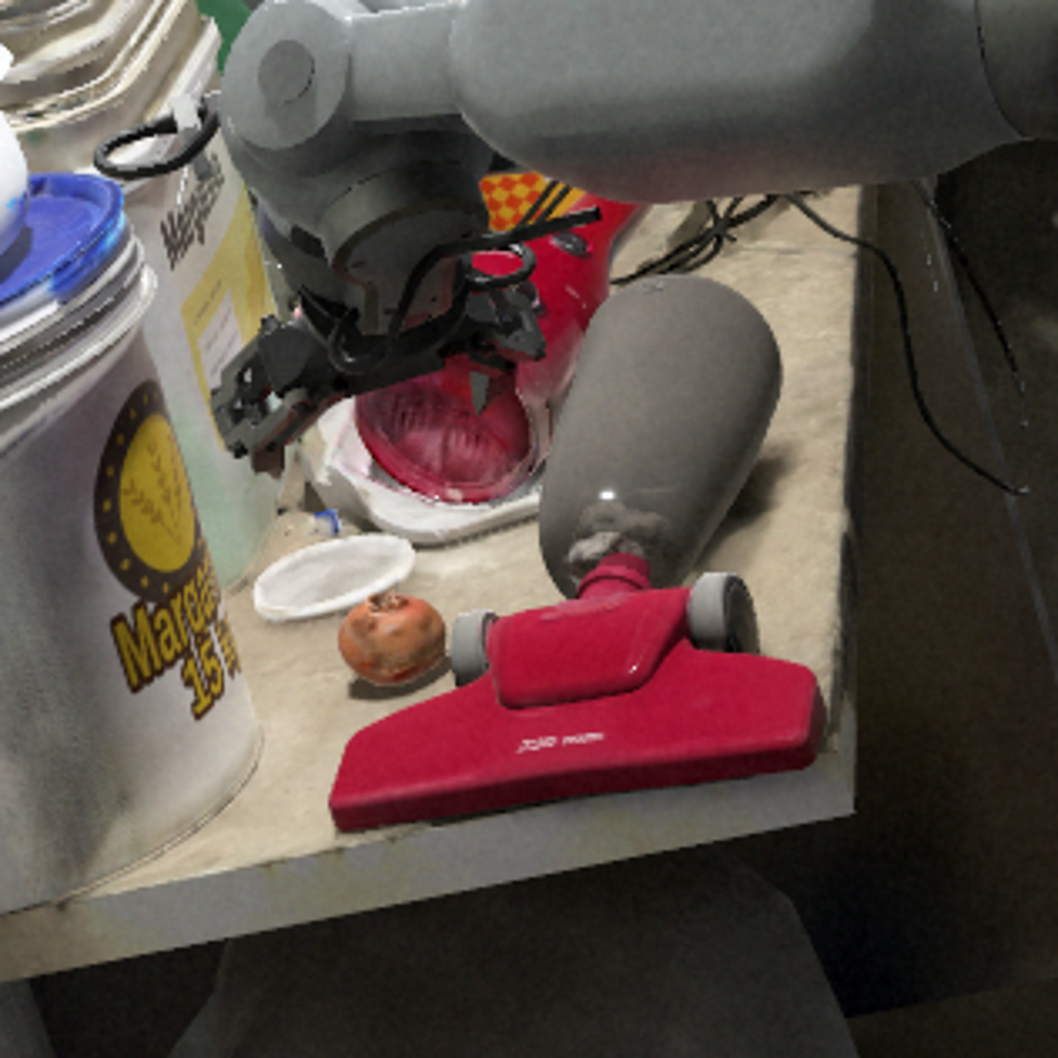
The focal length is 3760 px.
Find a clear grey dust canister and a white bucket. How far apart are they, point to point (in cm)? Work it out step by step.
Clear grey dust canister: pixel (647, 423), depth ~ 180.3 cm
White bucket: pixel (35, 704), depth ~ 169.8 cm
Difference across the image ~ 31.5 cm
Depth difference = 180.3 - 169.8 = 10.5 cm
Distance = sqrt(difference across the image**2 + depth difference**2) = sqrt(31.5**2 + 10.5**2) = 33.2 cm
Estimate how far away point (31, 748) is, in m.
1.703
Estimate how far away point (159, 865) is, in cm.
173.4
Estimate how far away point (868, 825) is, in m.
3.127
